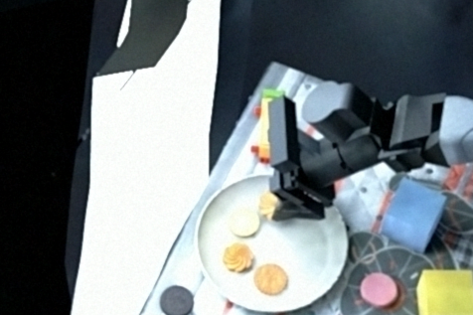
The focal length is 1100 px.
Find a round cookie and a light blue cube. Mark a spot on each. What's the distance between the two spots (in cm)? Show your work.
Round cookie: pixel (275, 280), depth ≈ 140.6 cm
Light blue cube: pixel (401, 215), depth ≈ 139.8 cm
Gap across the image ≈ 18.0 cm
Depth gap = 140.6 − 139.8 = 0.8 cm
Total distance = √(gap across the image² + depth gap²) = √(18.0² + 0.8²) = 18.0 cm
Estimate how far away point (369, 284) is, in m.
1.398
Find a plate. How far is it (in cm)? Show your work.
Location: (309, 257)
Edges: (202, 211), (335, 280)
Size in pixels = √((335 − 202)² + (280 − 211)²) = 150 px
True size ≈ 19.4 cm
Distance = focal length × true size ÷ size in pixels = 1100 × 19.4 ÷ 150 = 142.3 cm
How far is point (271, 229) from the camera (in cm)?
145.3
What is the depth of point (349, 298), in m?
1.398
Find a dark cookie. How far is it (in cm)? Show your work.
Location: (181, 297)
Edges: (159, 302), (194, 302)
Size in pixels = 194 − 159 = 35 px
True size ≈ 4.5 cm
Distance = focal length × true size ÷ size in pixels = 1100 × 4.5 ÷ 35 = 141.4 cm
